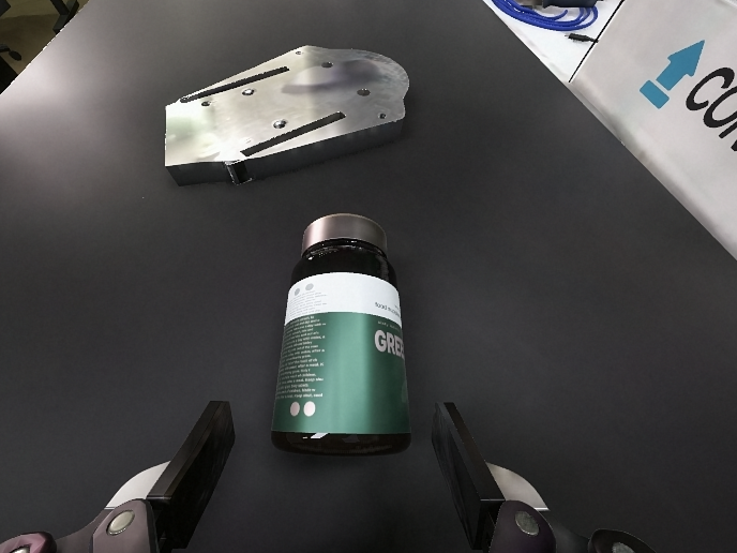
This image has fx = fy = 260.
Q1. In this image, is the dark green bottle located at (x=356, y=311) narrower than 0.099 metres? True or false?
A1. true

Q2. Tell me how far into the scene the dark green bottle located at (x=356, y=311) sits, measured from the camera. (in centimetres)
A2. 11.7 centimetres

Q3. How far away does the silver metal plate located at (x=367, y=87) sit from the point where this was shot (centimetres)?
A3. 28.5 centimetres

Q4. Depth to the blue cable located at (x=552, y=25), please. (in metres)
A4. 0.482 metres

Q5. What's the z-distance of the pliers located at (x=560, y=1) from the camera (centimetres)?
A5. 50.7 centimetres

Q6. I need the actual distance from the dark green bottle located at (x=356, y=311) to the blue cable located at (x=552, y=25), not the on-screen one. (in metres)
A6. 0.713 metres

